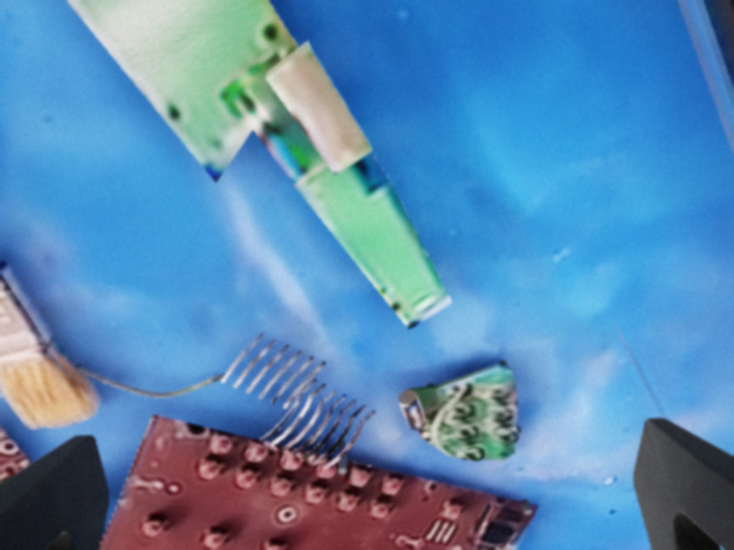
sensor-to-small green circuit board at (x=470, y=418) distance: 25.3 cm
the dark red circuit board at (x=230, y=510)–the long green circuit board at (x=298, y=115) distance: 15.4 cm
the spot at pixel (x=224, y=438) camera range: 24.1 cm
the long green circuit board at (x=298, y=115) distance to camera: 17.0 cm
